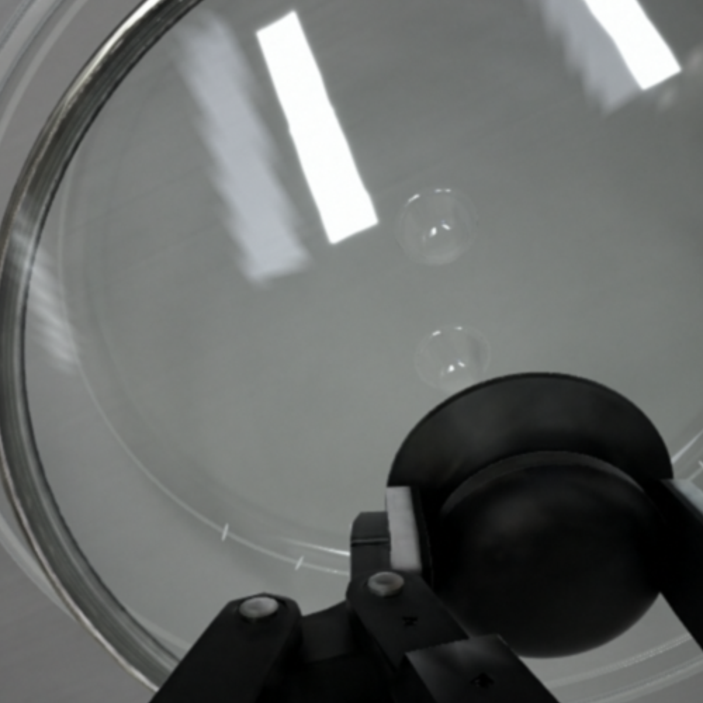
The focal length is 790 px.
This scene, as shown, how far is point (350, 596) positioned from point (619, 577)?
0.179 ft

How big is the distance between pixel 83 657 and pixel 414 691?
26.8cm

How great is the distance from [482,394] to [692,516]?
0.043 meters

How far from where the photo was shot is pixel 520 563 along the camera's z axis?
13.8 cm

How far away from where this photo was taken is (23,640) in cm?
31.1

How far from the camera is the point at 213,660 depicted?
9.9 centimetres

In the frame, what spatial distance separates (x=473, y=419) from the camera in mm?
154

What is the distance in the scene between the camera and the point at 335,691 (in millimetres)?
109

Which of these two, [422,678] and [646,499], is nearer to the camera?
[422,678]

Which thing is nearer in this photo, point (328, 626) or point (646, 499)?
point (328, 626)

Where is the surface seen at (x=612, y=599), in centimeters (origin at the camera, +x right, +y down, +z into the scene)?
(4.7, 4.5, 14.2)

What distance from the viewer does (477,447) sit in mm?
154

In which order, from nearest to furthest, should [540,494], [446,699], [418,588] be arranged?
1. [446,699]
2. [418,588]
3. [540,494]

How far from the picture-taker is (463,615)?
147 mm

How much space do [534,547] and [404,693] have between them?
2.02 inches

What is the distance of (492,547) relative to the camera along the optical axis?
138mm

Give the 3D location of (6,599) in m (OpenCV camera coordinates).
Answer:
(-0.131, 0.095, 0.300)

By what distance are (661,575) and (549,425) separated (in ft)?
0.110

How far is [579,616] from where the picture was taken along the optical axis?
14.3cm

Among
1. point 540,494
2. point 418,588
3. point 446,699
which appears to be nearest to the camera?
point 446,699

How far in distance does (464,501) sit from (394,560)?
0.070ft

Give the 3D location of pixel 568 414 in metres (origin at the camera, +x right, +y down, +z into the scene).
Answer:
(0.042, 0.012, 0.153)
